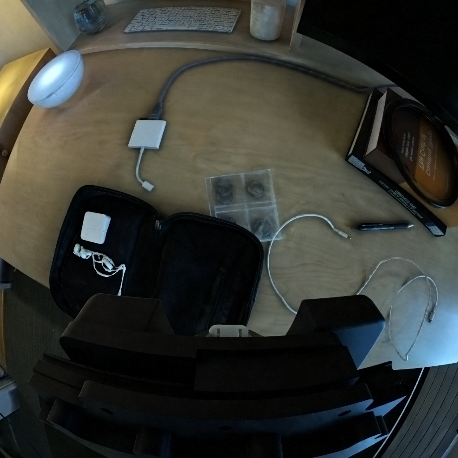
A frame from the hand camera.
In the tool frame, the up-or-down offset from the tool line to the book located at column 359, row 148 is 123 mm up.
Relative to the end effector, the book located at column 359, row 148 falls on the right.
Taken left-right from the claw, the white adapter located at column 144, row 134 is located 140 mm to the left.
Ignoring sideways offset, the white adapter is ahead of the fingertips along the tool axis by 269 mm.
